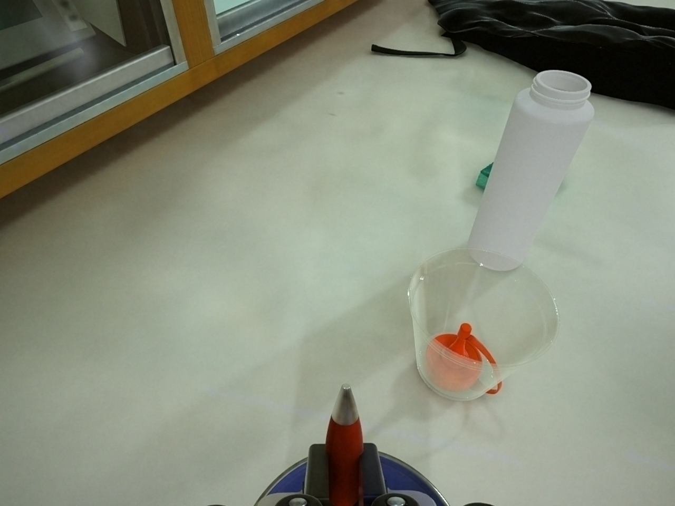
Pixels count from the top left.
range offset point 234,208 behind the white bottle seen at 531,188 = 12.6 centimetres
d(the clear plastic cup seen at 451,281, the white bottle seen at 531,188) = 9.3 centimetres
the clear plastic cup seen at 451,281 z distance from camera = 31.2 centimetres
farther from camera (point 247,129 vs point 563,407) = point 247,129
